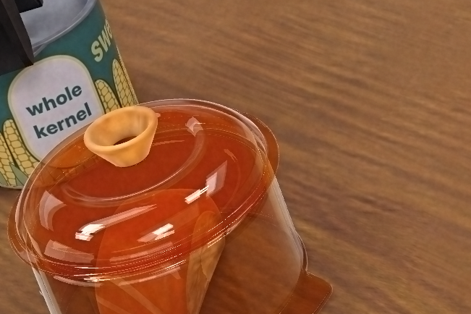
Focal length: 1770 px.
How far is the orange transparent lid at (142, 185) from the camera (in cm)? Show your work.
Physical size: about 8.7 cm
Edges: (13, 250), (265, 124)
Apparent size = sqrt((265 - 13)^2 + (250 - 124)^2) = 282 px
Distance = focal length * physical size / apparent size = 1770 * 8.7 / 282 = 54.6 cm
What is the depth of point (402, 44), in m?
0.675
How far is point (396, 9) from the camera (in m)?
0.699
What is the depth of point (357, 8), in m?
0.708
